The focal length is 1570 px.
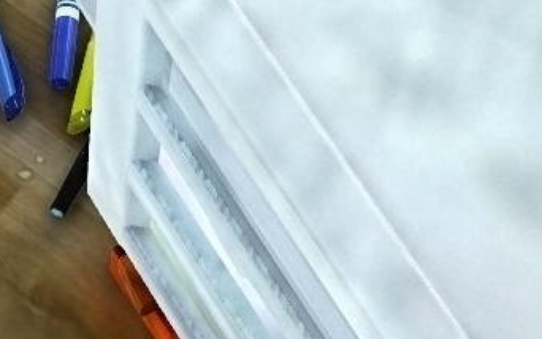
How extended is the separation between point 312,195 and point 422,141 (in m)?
0.054

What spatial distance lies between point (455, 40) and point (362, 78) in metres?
0.046

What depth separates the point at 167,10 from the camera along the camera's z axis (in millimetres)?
641

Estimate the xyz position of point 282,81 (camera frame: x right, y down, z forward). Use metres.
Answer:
(0.005, -0.035, 0.633)

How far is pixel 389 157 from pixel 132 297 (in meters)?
0.281

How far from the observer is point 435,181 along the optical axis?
24.65 inches

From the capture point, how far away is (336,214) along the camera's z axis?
0.609m

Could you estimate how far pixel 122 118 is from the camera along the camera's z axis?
0.752 metres

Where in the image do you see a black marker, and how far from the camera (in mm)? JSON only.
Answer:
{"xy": [75, 181], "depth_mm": 928}

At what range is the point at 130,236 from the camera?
842 millimetres

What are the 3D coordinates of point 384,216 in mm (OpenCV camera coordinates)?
(44, 18, 616)

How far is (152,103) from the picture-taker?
705 millimetres

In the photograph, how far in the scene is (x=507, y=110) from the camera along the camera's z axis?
2.117 ft

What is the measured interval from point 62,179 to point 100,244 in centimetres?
4.8

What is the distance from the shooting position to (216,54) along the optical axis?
63.4 centimetres
